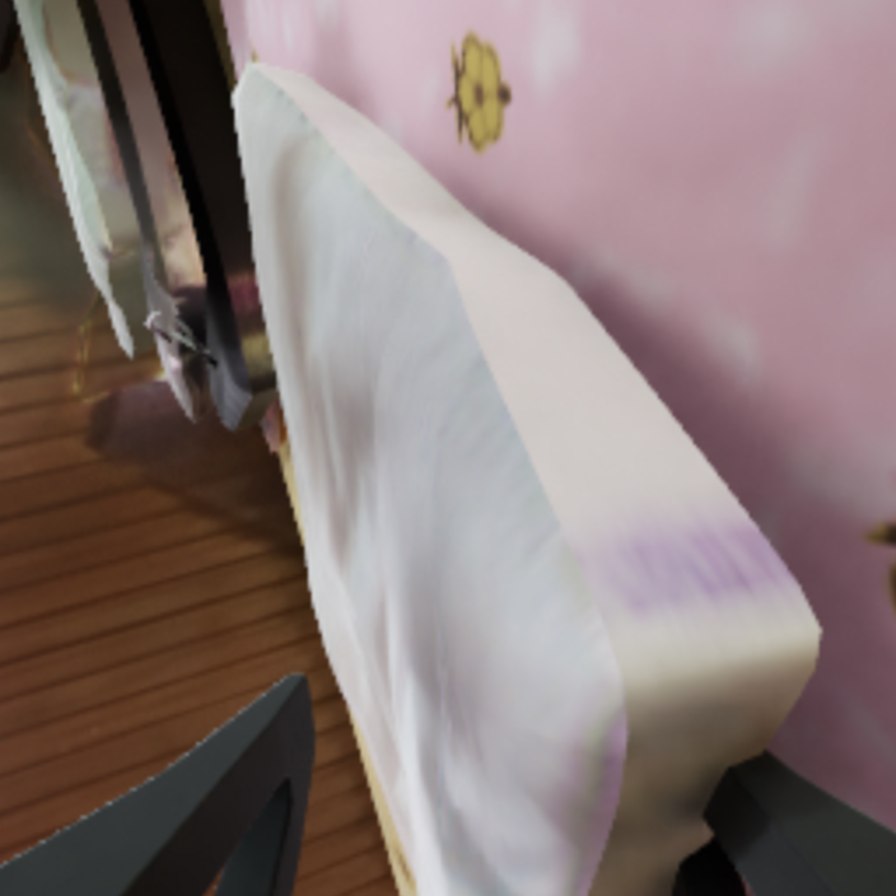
For the fingers to line up with the folded cloth located at (82, 152), the hand should shift 168 millimeters to the left.
Only counting the approach direction, the folded cloth located at (82, 152) is forward of the fingertip plane by 266 millimeters.
